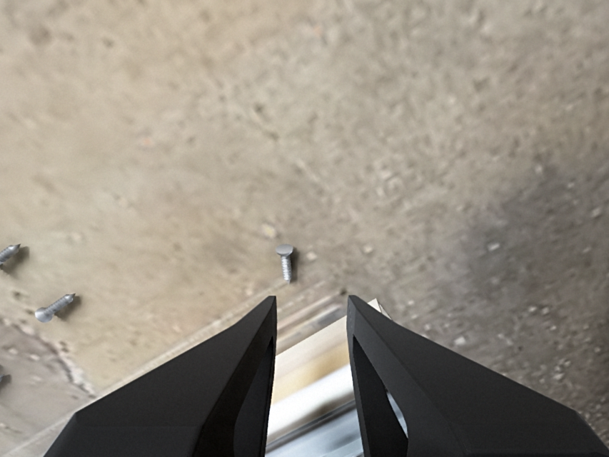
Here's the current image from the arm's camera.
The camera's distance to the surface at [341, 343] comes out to 145 millimeters.
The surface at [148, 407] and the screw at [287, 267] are 99 millimeters apart.
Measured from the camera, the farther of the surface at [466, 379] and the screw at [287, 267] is the screw at [287, 267].
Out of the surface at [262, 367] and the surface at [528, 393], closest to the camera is the surface at [528, 393].
